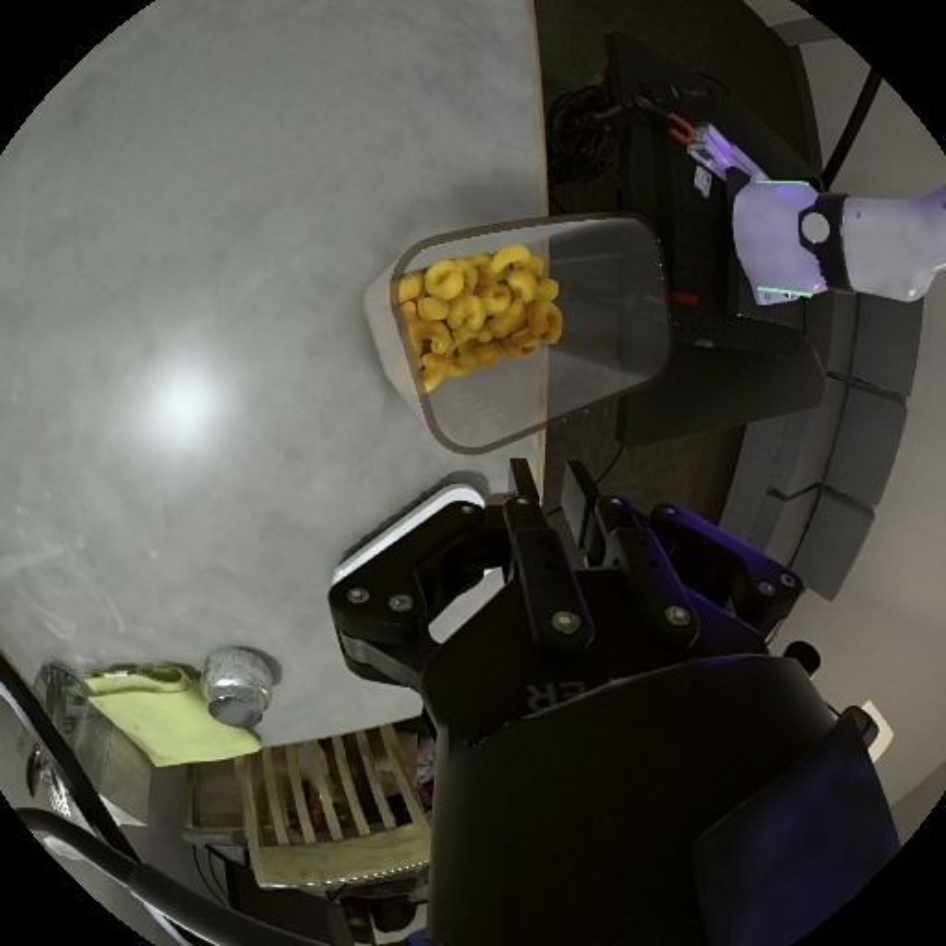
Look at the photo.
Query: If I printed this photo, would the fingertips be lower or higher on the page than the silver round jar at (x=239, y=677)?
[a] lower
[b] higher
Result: b
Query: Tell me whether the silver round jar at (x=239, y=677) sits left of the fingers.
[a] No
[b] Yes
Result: b
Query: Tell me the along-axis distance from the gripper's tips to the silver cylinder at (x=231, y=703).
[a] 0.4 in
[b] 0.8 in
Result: a
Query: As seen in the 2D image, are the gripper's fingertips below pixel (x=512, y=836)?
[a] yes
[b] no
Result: b
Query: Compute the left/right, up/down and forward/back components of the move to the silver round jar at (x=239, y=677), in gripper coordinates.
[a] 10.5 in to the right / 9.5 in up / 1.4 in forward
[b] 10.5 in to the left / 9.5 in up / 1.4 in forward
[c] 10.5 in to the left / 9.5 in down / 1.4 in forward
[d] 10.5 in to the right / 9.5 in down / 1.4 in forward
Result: c
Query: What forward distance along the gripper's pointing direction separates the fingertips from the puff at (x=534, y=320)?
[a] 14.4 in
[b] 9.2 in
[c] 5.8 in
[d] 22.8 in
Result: c
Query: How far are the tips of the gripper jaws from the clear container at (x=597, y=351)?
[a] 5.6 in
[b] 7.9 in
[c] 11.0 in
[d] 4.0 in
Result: a
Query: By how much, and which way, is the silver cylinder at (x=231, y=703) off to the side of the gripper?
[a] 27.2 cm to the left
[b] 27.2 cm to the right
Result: a
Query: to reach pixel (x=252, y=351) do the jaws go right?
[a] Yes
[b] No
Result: b
